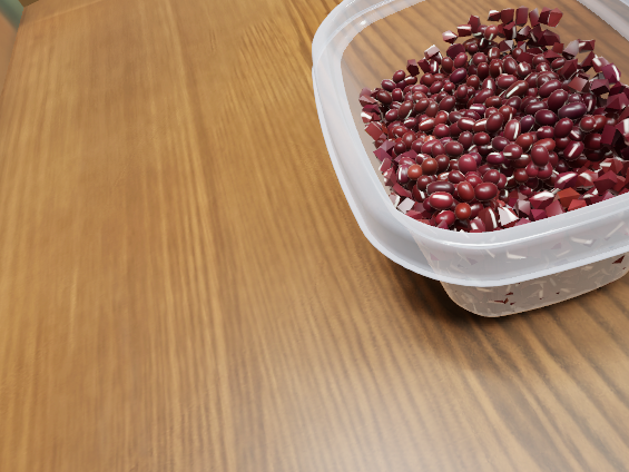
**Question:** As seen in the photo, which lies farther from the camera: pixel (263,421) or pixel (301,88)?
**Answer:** pixel (301,88)

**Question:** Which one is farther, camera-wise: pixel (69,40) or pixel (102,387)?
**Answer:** pixel (69,40)

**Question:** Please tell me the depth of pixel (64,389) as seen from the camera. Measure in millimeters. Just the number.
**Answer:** 247

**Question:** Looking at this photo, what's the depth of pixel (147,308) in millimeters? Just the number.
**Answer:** 261

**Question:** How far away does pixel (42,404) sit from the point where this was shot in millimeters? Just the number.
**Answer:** 245

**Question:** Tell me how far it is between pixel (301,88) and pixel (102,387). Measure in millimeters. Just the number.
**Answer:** 208

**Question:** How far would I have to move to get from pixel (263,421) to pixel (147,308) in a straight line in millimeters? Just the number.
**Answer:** 90

